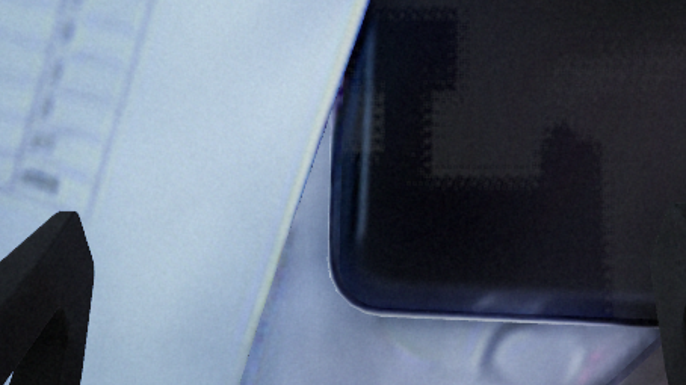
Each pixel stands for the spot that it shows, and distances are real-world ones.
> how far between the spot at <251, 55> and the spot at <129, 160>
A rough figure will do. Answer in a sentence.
The actual distance between the spot at <251, 55> and the spot at <129, 160> is close to 4 cm.
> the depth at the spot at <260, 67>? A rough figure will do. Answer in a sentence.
From the lens, the spot at <260, 67> is about 18 cm away.
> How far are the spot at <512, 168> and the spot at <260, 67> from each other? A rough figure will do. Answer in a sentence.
The spot at <512, 168> and the spot at <260, 67> are 6 cm apart.
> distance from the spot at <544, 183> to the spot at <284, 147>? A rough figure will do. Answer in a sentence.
The real-world distance between the spot at <544, 183> and the spot at <284, 147> is approximately 5 cm.
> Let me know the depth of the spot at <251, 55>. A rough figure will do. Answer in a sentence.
From the viewpoint of this photo, the spot at <251, 55> is 18 cm away.
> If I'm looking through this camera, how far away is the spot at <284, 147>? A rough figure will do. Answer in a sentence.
The range from the camera to the spot at <284, 147> is 18 cm.
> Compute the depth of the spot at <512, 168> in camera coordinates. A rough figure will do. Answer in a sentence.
The camera is separated from the spot at <512, 168> by 18 cm.
